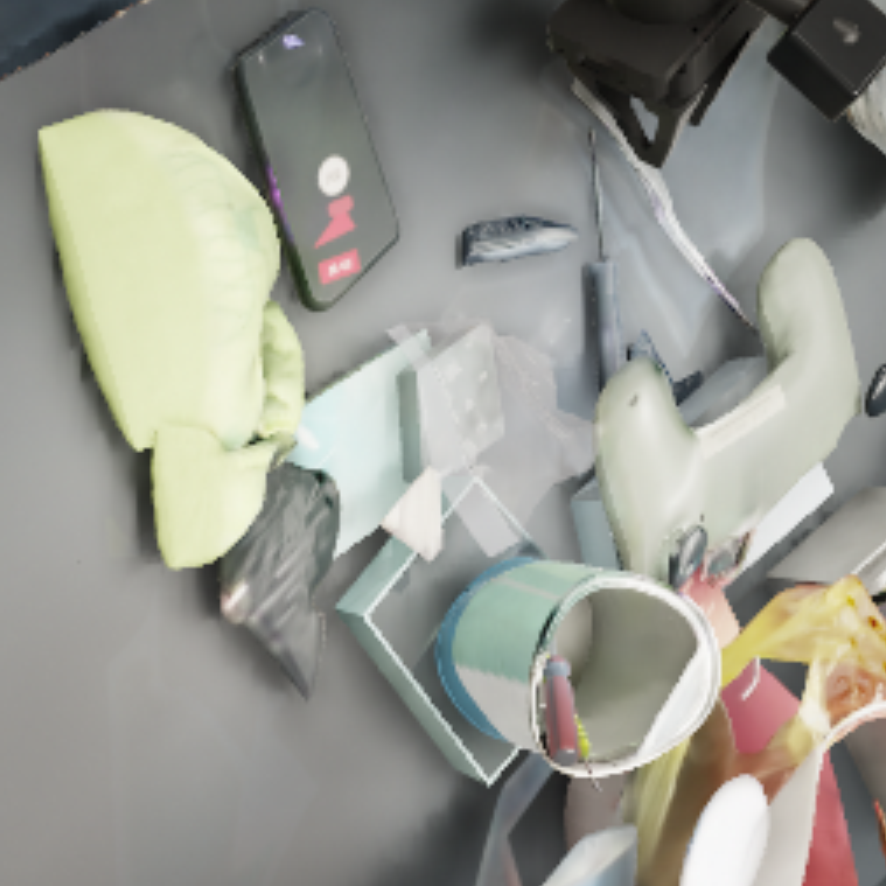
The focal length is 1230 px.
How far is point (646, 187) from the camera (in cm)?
68.2
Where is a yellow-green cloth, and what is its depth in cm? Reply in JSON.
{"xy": [131, 222], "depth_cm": 54.0}
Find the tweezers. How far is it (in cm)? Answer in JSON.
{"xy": [660, 194], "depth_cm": 67.9}
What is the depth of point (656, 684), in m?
0.600
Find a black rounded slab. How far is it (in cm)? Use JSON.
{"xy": [337, 211], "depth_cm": 59.4}
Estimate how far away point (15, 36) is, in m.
0.586
